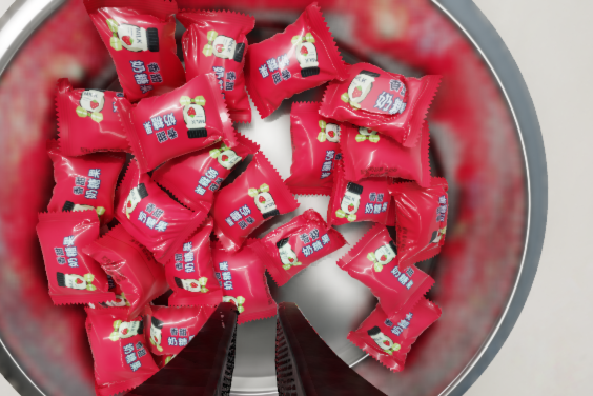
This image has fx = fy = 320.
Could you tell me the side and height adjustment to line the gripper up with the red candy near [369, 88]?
5 cm to the right, 8 cm up.
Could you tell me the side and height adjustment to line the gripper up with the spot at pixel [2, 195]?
10 cm to the left, 4 cm up.
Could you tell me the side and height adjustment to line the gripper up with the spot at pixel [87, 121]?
7 cm to the left, 7 cm up.
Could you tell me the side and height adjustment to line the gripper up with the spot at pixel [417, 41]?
6 cm to the right, 10 cm up.
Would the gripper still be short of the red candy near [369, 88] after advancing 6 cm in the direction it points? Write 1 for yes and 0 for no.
0
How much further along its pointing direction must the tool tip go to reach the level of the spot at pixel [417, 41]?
3 cm.
